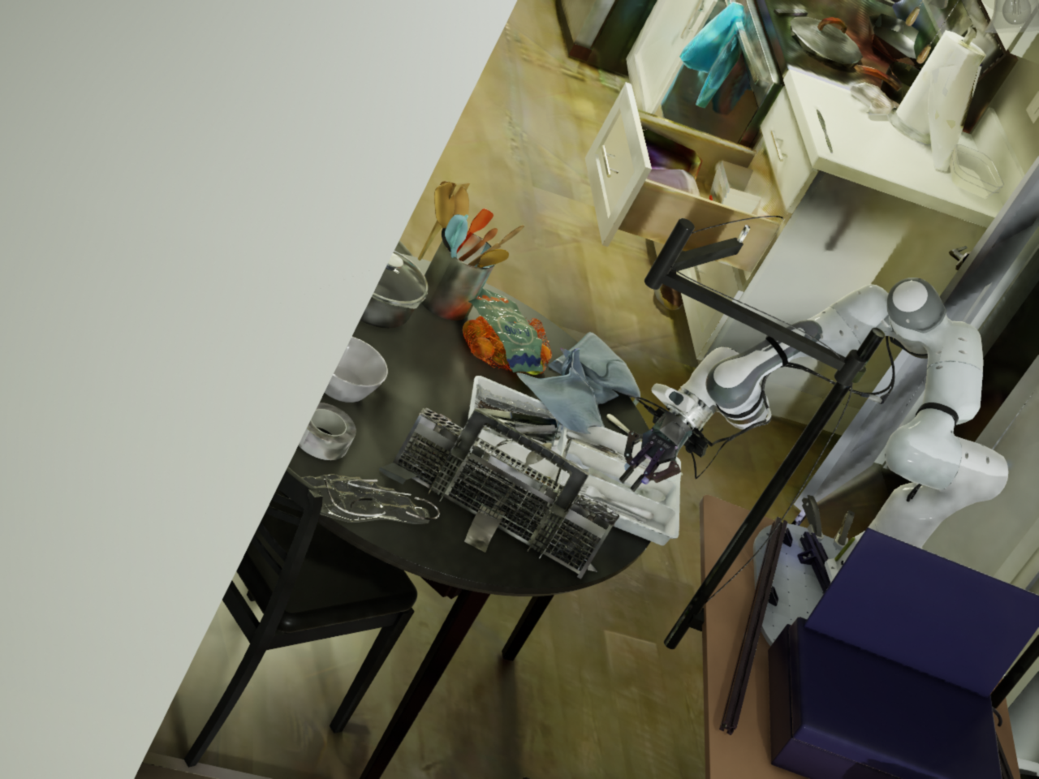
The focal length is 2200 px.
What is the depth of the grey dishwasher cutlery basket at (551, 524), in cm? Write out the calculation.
True size ≈ 44.9 cm
Edge pixels: (411, 427), (605, 537)
Size in pixels = √((605 - 411)² + (537 - 427)²) = 223 px
Depth = focal length · true size / size in pixels = 2200 · 44.9 / 223 = 443.0 cm
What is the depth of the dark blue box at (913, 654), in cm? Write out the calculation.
True size ≈ 40.9 cm
Edge pixels: (871, 767), (949, 559)
Size in pixels = √((949 - 871)² + (767 - 559)²) = 222 px
Depth = focal length · true size / size in pixels = 2200 · 40.9 / 222 = 405.3 cm
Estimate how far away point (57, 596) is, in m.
3.519
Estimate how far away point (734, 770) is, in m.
3.958
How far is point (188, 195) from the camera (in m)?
3.058
